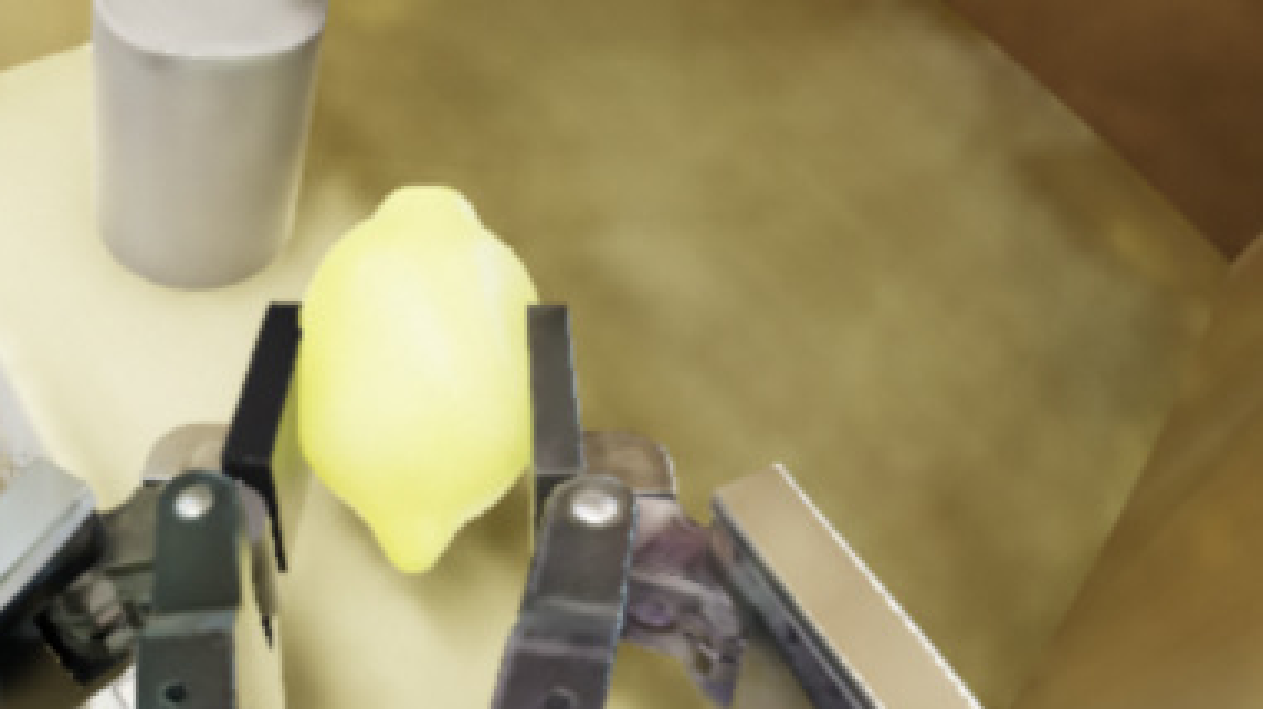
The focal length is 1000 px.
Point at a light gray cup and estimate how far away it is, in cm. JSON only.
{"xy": [243, 101], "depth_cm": 16.3}
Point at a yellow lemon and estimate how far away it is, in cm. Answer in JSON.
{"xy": [412, 409], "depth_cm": 13.1}
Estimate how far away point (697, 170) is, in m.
0.268
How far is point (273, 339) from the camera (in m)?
0.142
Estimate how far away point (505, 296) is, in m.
0.144
